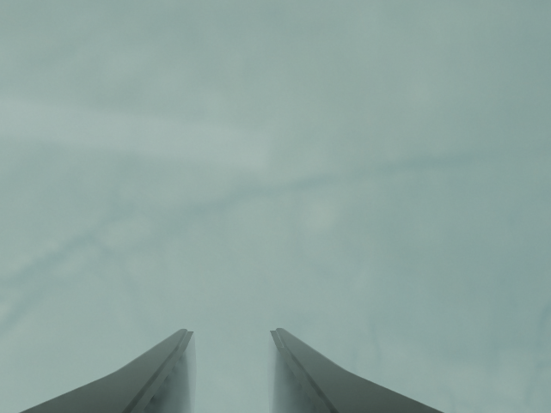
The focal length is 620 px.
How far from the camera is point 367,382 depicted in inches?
2.61

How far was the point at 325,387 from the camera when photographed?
6.4 cm

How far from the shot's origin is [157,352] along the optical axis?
8.3 centimetres

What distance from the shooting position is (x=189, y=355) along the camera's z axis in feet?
0.31

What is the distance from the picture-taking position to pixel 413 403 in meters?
0.06

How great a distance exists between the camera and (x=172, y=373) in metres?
0.07

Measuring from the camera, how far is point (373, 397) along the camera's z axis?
0.06m

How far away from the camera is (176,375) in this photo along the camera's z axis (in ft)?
0.26
